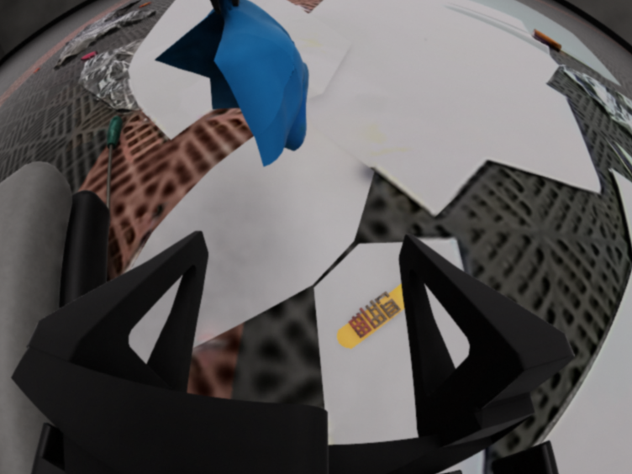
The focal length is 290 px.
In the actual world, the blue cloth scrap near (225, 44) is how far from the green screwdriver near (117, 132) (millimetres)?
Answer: About 481 millimetres.
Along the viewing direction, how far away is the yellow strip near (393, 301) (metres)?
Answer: About 0.301 metres.
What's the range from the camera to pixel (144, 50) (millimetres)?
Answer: About 650 millimetres.
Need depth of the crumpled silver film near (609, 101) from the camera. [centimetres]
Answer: About 55.4 centimetres.
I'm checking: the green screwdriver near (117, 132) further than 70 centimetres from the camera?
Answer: No.
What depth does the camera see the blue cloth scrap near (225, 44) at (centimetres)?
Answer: About 13.5 centimetres.
